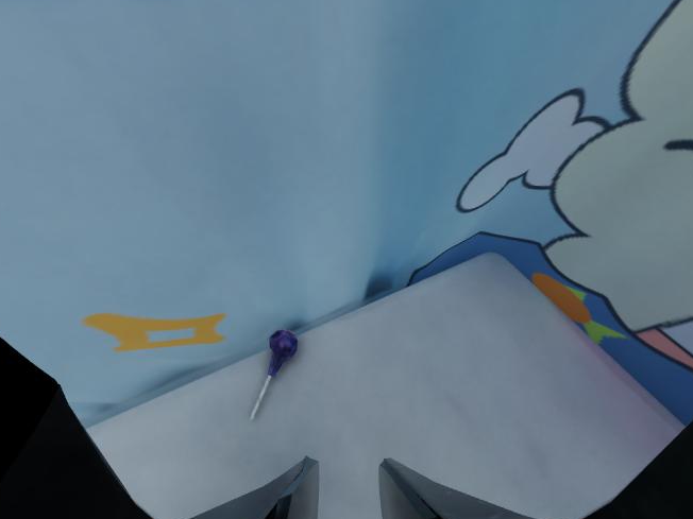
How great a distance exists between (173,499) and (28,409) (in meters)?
0.28

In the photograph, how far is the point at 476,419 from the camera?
0.23 m

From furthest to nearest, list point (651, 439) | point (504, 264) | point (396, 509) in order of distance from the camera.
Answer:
point (504, 264), point (651, 439), point (396, 509)

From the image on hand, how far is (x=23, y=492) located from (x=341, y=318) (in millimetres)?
273

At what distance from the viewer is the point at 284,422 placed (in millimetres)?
221

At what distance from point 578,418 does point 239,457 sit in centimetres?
29.2

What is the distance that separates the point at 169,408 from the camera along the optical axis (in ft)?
0.73

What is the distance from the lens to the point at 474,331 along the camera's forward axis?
27.2 cm

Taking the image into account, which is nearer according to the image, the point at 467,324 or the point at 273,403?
the point at 273,403

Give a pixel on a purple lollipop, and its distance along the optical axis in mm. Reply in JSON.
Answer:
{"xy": [286, 347], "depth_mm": 236}

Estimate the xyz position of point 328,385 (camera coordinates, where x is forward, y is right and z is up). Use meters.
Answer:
(0.238, -0.016, -0.122)

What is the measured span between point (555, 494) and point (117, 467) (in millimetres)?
340

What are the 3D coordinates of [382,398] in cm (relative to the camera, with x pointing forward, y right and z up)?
(23.4, 3.3, -13.1)

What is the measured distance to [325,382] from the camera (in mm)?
240

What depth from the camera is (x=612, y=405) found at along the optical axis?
236 mm

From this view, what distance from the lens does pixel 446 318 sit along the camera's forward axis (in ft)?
0.92

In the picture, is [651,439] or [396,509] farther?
[651,439]

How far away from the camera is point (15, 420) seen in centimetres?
1.2
